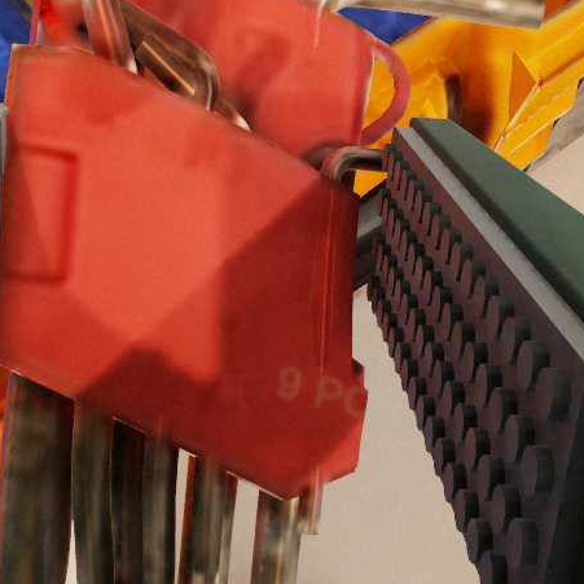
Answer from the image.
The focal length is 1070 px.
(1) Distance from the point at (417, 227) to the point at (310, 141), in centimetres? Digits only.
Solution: 2.8
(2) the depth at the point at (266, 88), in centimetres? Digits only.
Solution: 12.9
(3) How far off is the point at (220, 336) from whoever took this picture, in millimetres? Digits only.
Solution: 117
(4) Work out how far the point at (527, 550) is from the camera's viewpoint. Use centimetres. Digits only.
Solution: 6.5
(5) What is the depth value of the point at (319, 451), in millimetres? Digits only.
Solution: 118
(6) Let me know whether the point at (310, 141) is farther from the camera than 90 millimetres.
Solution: yes
